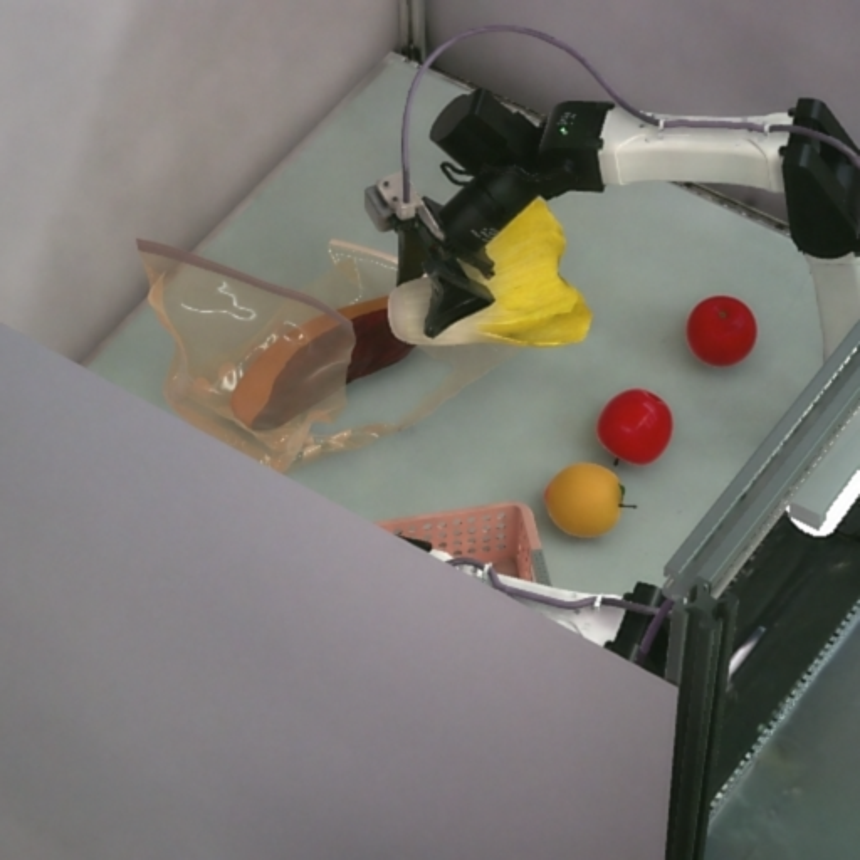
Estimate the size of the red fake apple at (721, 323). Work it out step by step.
Real size ≈ 7.7 cm
Endpoints: (721, 295), (721, 367)
Size in pixels = 367 - 295 = 72 px
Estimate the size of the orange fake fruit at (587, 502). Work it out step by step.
Real size ≈ 7.8 cm
Endpoints: (564, 467), (607, 532)
Size in pixels = sqrt((607 - 564)^2 + (532 - 467)^2) = 78 px
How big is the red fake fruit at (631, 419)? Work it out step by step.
Real size ≈ 7.8 cm
Endpoints: (616, 395), (656, 460)
Size in pixels = sqrt((656 - 616)^2 + (460 - 395)^2) = 76 px
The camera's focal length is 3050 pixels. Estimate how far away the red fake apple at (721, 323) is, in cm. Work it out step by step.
Depth = focal length * real size / size in pixels = 3050 * 7.7 / 72 = 326.2 cm
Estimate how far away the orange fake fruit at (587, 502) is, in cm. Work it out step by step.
Depth = focal length * real size / size in pixels = 3050 * 7.8 / 78 = 305.0 cm
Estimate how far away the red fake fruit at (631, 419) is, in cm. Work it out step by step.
Depth = focal length * real size / size in pixels = 3050 * 7.8 / 76 = 313.0 cm
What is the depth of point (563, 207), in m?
3.42
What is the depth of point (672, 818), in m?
2.00
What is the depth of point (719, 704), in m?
1.90
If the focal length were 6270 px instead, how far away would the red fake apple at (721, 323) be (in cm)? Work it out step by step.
Depth = focal length * real size / size in pixels = 6270 * 7.7 / 72 = 670.5 cm
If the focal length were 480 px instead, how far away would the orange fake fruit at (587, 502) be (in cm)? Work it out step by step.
Depth = focal length * real size / size in pixels = 480 * 7.8 / 78 = 48.0 cm
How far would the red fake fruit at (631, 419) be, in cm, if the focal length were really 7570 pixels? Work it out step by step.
Depth = focal length * real size / size in pixels = 7570 * 7.8 / 76 = 776.9 cm
